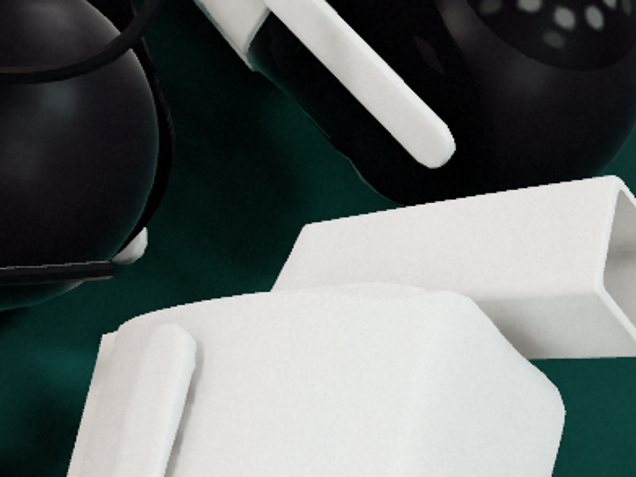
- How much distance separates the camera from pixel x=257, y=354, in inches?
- 30.0 inches.
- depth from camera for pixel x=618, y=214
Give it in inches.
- 31.6 inches.
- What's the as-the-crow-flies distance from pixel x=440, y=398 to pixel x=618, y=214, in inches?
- 3.0 inches.
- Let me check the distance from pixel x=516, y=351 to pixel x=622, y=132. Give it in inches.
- 5.1 inches.
